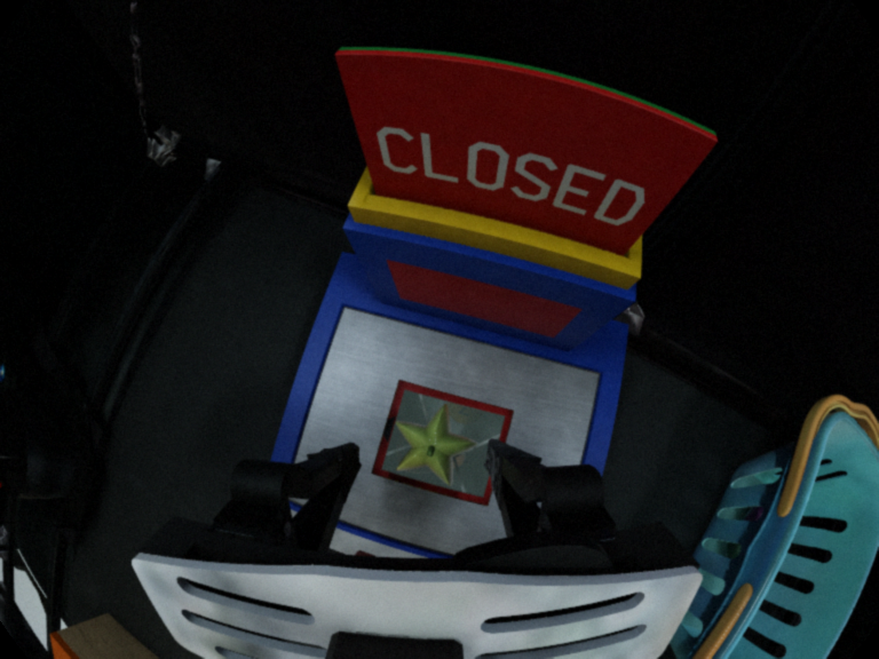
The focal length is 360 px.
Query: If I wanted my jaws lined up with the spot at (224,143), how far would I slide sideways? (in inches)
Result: 9.7 in left to line up with the spot at (224,143).
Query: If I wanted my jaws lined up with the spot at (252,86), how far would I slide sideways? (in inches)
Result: 5.6 in left to line up with the spot at (252,86).
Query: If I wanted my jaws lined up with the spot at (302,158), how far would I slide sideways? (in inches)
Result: 4.8 in left to line up with the spot at (302,158).
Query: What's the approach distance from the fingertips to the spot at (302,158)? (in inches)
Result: Approx. 5.8 in.
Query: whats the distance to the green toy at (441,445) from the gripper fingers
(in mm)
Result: 11 mm from the fingertips.
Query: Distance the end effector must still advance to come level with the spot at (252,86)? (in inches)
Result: The spot at (252,86): 2.6 in.
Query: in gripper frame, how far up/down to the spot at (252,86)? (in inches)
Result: The gripper's vertical error to the spot at (252,86), expressed in its own frame, is 10.0 in up.
